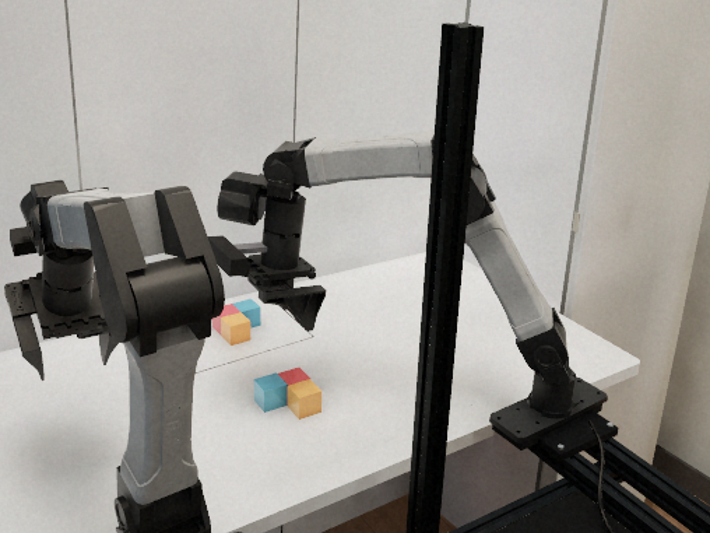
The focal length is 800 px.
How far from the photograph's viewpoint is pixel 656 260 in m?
1.690

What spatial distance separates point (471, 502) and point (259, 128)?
1.115 metres

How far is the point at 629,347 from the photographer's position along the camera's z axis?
5.772 ft

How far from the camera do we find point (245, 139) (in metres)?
1.503

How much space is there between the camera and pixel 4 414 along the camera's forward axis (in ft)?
4.162

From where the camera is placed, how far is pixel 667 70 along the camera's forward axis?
147.4cm

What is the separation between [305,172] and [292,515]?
465 mm

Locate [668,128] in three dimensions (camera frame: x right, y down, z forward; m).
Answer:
(0.629, -0.277, 1.542)

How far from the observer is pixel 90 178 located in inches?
54.38

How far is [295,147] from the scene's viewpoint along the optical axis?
112.4 cm

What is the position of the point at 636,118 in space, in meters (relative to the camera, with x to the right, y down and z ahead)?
(0.539, -0.284, 1.478)

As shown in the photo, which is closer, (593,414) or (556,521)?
(556,521)

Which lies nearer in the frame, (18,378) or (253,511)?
(253,511)

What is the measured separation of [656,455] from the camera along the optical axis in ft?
7.623

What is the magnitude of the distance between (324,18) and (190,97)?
294mm

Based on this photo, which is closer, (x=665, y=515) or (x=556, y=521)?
(x=556, y=521)

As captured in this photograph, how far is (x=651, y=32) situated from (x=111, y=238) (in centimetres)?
111.7

